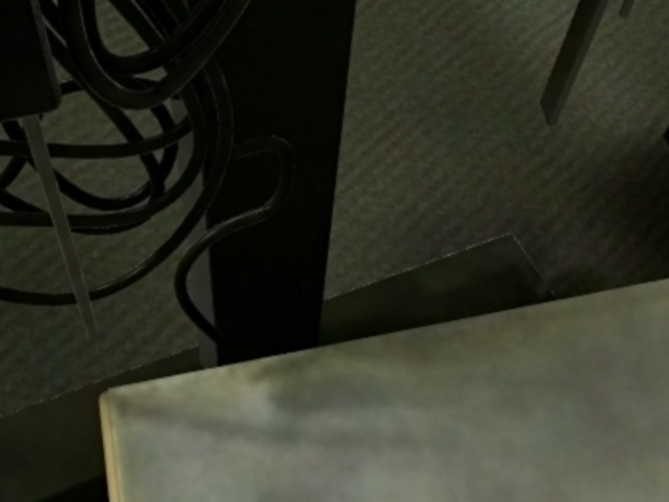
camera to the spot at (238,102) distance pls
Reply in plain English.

The range from the camera to the spot at (238,102) is 483 millimeters.

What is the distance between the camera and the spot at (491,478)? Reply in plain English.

Relative to the camera, the spot at (491,478) sits at a depth of 429 millimeters.

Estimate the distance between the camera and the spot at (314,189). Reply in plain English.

In this image, the depth of the spot at (314,189) is roughly 580 millimeters.

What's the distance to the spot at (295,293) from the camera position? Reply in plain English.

From the look of it, the spot at (295,293) is 682 millimeters from the camera.

